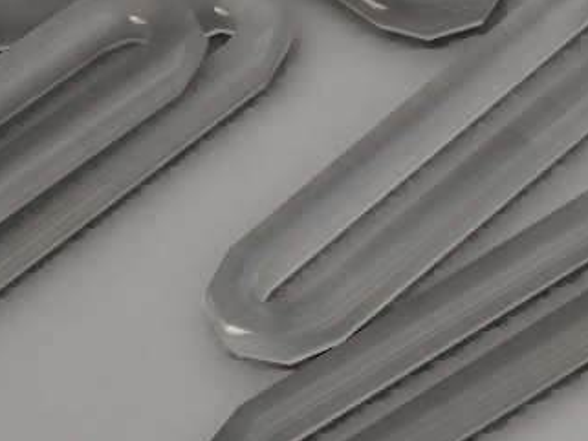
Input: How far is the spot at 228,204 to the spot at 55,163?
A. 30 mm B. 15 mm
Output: B
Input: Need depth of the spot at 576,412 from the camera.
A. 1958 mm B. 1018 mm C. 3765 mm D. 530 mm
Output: D
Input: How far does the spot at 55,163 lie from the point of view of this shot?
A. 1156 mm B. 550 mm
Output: B
